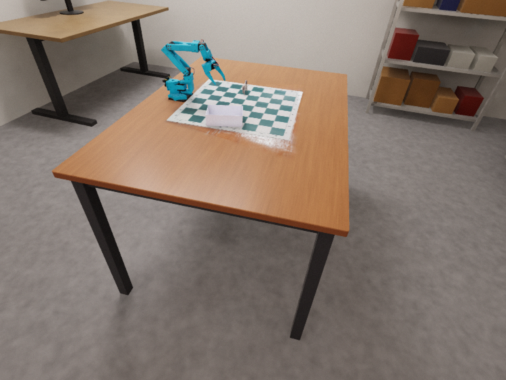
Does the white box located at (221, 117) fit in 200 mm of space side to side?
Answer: Yes
